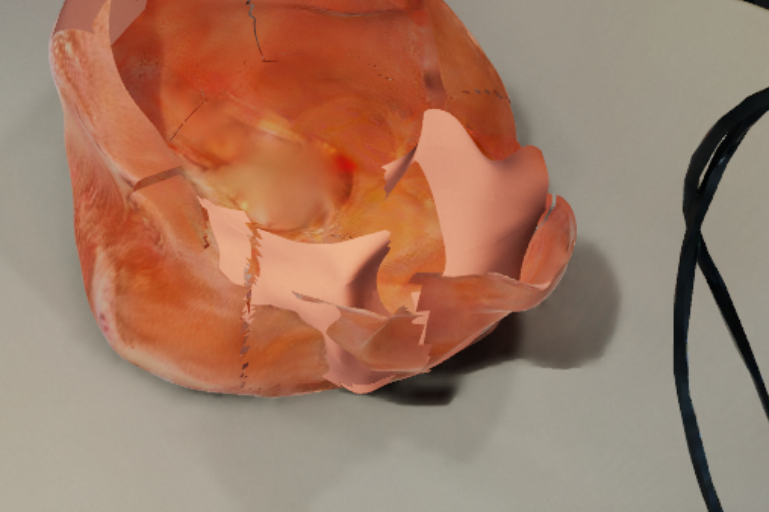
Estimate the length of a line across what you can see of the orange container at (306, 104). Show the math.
Real size ≈ 20.0 cm
Edge pixels: (74, 234), (459, 19)
Size in the image = √((459 − 74)² + (234 − 19)²) = 441 px
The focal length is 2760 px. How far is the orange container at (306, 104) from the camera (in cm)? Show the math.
Distance = focal length × real size ÷ size in the image = 2760 × 20.0 ÷ 441 = 125.2 cm
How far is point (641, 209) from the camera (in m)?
1.253
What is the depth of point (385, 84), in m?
1.299
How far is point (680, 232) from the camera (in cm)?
124.4
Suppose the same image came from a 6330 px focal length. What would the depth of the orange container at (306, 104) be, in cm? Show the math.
Distance = focal length × real size ÷ size in the image = 6330 × 20.0 ÷ 441 = 287.1 cm
